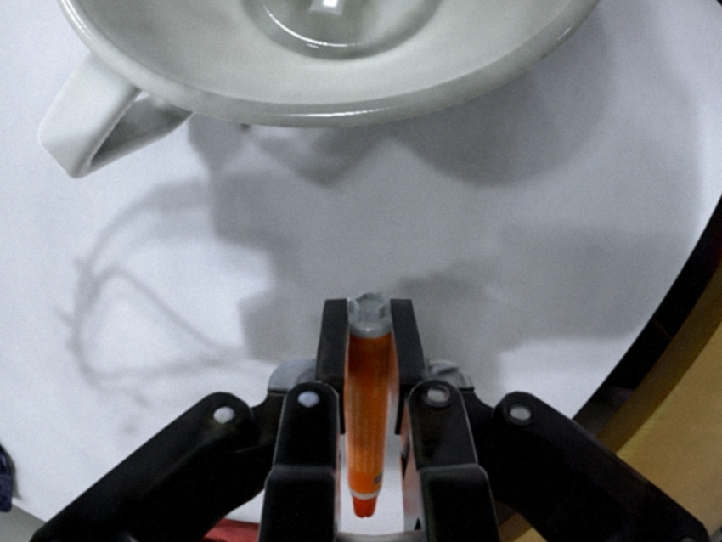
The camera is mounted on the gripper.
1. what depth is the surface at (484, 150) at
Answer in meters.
0.140
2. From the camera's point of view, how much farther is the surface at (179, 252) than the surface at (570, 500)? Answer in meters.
0.098
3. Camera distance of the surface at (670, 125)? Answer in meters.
0.129
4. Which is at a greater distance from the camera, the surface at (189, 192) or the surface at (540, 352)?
surface at (540, 352)
